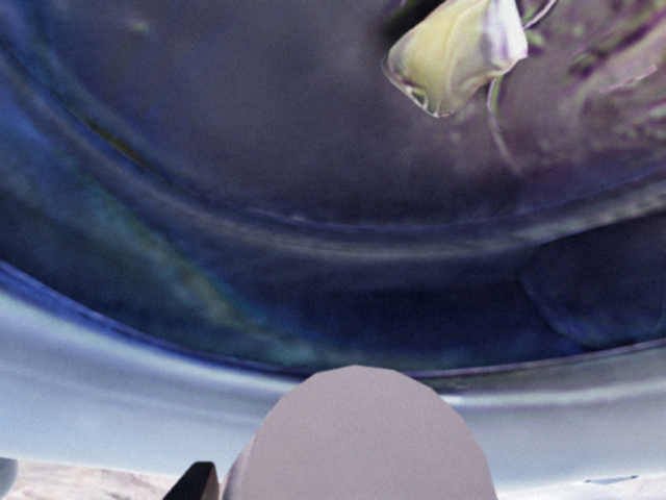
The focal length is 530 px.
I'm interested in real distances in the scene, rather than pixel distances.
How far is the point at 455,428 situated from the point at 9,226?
11.60 inches

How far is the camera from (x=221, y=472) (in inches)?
11.57

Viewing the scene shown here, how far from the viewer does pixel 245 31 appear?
252mm

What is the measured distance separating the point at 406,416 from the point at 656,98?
1.090ft

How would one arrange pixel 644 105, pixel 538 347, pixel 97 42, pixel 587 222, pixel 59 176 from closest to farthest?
1. pixel 97 42
2. pixel 59 176
3. pixel 587 222
4. pixel 644 105
5. pixel 538 347

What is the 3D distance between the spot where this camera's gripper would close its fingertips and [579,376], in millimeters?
203

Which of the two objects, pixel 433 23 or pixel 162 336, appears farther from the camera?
pixel 162 336

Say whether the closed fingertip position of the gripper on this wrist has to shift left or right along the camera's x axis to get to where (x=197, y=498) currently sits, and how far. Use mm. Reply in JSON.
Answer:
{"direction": "left", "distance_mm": 25}

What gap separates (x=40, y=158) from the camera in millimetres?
280

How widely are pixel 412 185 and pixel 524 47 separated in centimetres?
11.9

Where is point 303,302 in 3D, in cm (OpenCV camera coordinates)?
(-2.2, 3.8, 38.7)

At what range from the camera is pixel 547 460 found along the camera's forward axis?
0.29 m

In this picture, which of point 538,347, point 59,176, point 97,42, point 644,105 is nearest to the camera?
point 97,42

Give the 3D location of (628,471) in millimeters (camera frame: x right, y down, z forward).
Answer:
(161, 121, 290)

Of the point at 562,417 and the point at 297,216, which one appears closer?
the point at 562,417

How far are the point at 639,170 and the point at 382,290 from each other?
0.19m

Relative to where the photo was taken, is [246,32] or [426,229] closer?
[246,32]

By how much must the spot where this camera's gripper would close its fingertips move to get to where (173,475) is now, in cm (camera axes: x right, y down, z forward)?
(-9.0, 8.0, 18.7)

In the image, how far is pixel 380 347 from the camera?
1.297 ft

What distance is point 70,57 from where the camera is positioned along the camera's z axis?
235 mm

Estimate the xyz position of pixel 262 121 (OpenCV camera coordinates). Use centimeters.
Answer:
(-3.8, -7.0, 28.9)

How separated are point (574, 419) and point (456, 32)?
0.20 m

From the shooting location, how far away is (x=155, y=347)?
0.789ft

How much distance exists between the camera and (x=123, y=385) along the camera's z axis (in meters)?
0.23

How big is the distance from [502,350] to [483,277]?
0.180 feet

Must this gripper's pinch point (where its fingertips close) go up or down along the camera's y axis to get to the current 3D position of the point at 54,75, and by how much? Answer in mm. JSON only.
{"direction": "up", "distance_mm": 125}

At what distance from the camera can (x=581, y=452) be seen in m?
0.28
